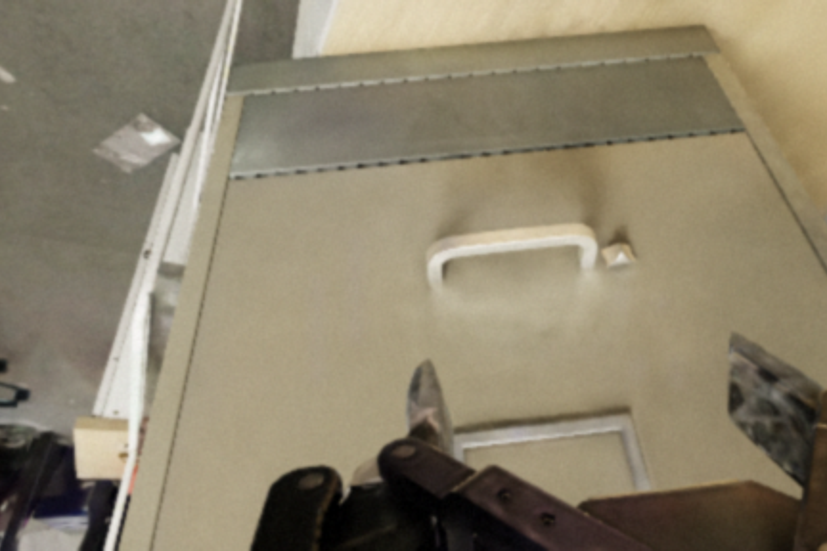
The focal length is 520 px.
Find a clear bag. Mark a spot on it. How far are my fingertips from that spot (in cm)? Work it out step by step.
Where the fingertips would meet: pixel (568, 369), depth ≈ 17.1 cm
Clear bag: pixel (146, 136), depth ≈ 151.7 cm
Ahead = object depth - fingertip depth = 151.7 - 17.1 = 134.6 cm
Right of the fingertips ≈ -99.1 cm
Down from the fingertips ≈ -43.9 cm
Total distance = sqrt(ahead^2 + right^2 + down^2) = sqrt(134.6^2 + (-99.1)^2 + (-43.9)^2) = 172.8 cm
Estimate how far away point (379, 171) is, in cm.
34.0
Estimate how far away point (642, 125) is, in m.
0.357
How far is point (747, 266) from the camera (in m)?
0.292
